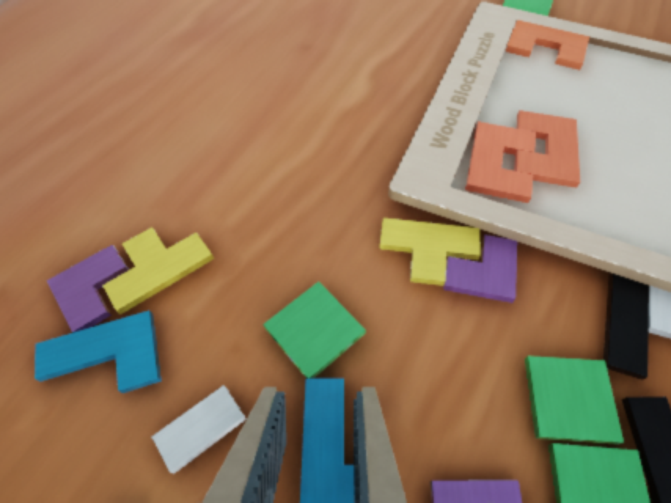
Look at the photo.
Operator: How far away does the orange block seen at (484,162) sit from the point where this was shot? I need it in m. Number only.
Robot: 0.215
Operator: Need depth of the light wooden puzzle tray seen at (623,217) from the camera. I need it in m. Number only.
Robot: 0.202
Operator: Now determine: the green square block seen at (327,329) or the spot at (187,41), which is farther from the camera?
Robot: spot at (187,41)
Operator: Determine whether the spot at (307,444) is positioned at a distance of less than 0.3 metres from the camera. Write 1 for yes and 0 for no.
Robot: 1
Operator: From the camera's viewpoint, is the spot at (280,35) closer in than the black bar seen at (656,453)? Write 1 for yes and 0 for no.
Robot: 0
